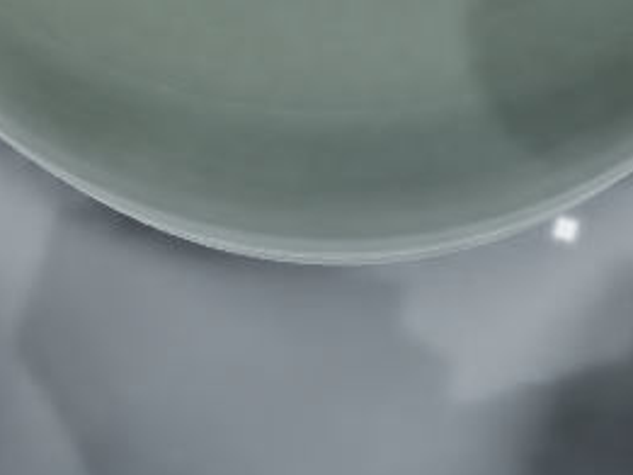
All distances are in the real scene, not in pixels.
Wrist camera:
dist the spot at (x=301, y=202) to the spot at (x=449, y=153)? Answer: about 1.6 centimetres
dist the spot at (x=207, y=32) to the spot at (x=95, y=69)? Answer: about 1.1 centimetres
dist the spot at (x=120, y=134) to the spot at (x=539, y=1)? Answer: about 3.9 centimetres
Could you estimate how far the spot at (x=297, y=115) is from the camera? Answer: about 7.9 centimetres
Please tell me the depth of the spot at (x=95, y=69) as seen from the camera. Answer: about 8.0 centimetres
